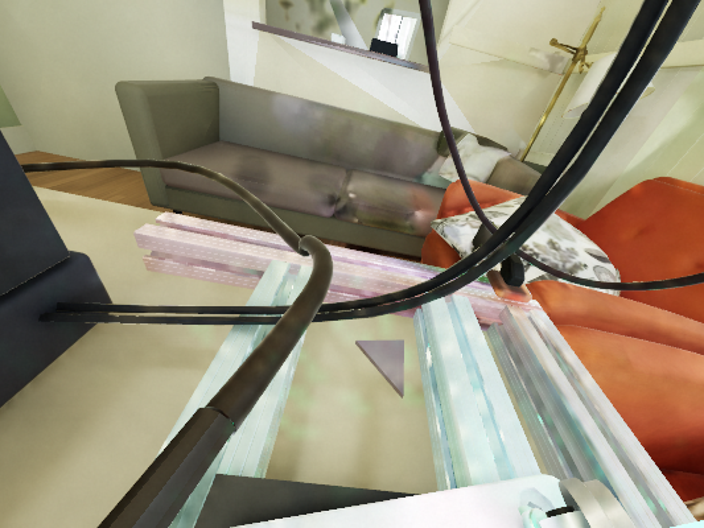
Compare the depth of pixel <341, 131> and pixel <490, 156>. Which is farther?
Pixel <341, 131>
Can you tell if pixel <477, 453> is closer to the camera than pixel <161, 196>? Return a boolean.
True
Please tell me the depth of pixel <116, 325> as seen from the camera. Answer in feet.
0.6 feet
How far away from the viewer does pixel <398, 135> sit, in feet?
5.2 feet
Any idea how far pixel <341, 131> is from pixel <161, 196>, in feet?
3.5 feet
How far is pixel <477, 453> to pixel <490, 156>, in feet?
5.3 feet
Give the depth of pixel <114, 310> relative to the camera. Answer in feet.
0.5 feet
